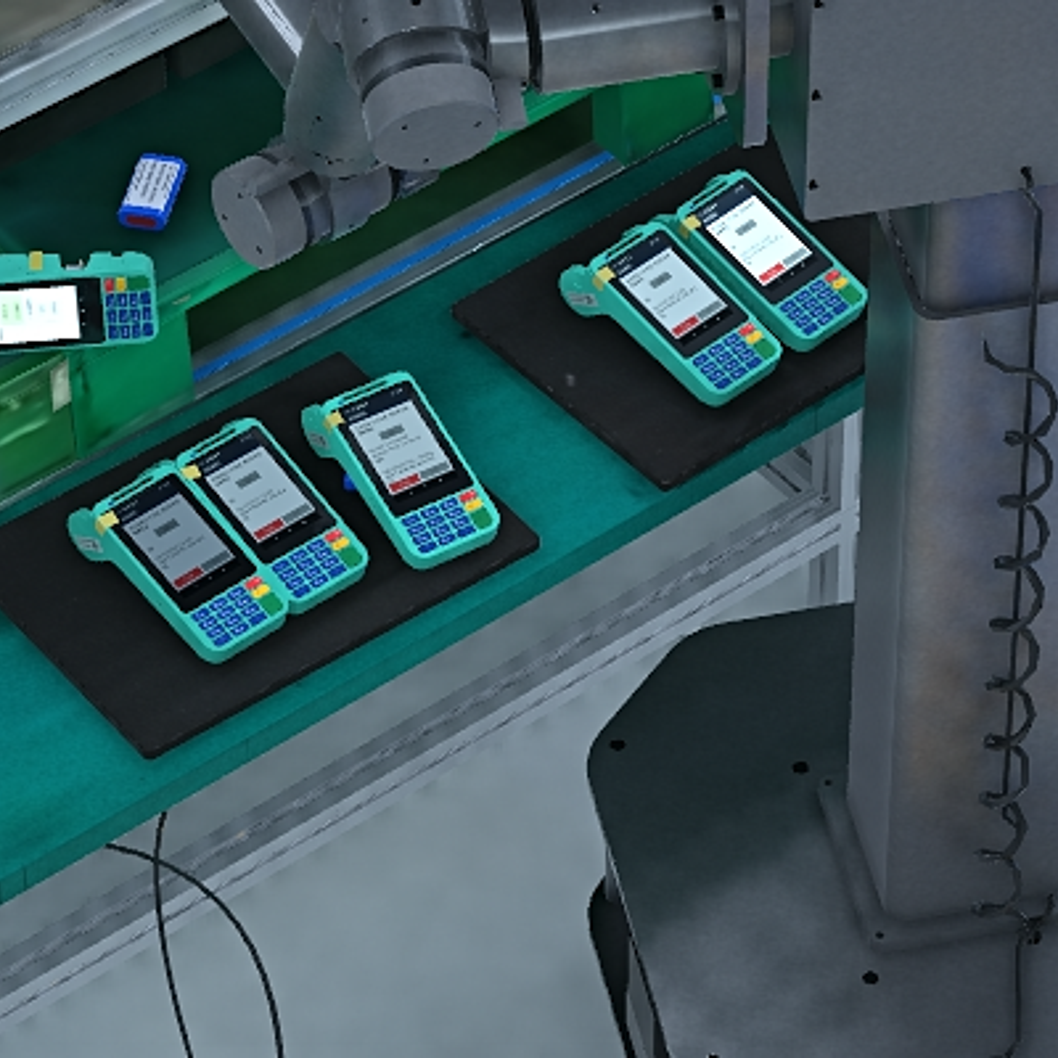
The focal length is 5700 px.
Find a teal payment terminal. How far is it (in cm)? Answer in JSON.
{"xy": [683, 329], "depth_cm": 427.9}
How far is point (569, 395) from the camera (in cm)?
427.9
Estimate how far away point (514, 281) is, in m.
4.367
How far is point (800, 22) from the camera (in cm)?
366.6
